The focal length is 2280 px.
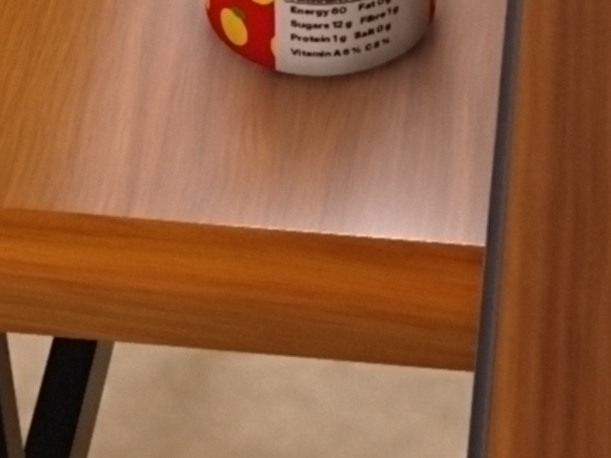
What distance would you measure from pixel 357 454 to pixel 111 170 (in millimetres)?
777

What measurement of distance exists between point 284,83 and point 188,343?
0.232ft

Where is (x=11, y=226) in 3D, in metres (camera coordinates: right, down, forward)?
(-0.071, -0.001, 0.553)

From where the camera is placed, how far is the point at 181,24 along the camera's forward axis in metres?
0.601

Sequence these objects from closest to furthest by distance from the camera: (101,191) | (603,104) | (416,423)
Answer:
(603,104)
(101,191)
(416,423)

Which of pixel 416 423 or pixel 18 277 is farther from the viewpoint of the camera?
pixel 416 423

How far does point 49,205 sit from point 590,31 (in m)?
0.171

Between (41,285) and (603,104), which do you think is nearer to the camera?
(603,104)

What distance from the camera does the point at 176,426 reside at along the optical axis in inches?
52.61

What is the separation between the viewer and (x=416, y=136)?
57.0cm

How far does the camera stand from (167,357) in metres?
1.374

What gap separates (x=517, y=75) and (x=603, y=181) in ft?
0.103

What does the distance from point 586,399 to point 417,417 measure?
3.203 feet

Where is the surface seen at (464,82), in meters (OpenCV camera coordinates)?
(0.041, -0.038, 0.584)

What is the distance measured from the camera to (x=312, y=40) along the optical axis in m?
0.576

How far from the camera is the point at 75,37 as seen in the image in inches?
23.53

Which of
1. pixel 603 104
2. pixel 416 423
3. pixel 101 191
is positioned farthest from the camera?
pixel 416 423

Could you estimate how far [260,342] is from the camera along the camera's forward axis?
0.572 meters

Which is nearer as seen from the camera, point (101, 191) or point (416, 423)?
point (101, 191)

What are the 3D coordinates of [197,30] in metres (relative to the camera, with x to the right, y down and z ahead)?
(-0.028, -0.052, 0.599)

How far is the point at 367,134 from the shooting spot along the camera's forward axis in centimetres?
57.1

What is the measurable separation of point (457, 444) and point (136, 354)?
20.2cm

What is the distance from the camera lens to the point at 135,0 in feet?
1.995
